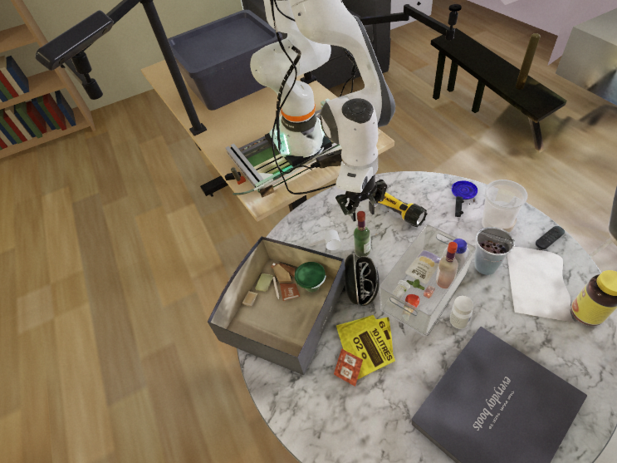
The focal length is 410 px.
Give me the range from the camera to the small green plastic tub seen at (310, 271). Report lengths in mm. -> The camera is 1188 millimetres from the small green plastic tub seen at (310, 271).
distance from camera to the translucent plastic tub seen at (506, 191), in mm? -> Approximately 1248 millimetres.
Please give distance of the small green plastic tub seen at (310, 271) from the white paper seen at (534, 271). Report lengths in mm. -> Around 646 millimetres, point to point.
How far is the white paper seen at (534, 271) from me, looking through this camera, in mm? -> 1171 millimetres, roughly.
